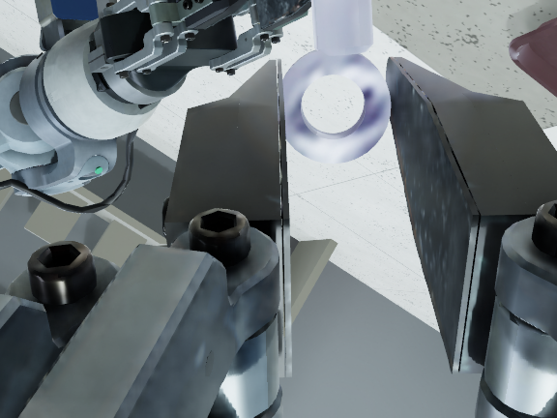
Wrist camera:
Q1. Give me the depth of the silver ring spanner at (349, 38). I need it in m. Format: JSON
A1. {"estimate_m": 0.122}

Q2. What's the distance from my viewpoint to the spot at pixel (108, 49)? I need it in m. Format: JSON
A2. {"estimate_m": 0.437}

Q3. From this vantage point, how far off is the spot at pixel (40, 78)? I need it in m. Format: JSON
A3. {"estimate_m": 0.529}

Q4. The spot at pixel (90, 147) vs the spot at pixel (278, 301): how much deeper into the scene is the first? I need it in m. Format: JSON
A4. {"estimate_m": 0.482}

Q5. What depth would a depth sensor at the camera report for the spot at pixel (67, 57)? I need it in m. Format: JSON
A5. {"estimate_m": 0.500}

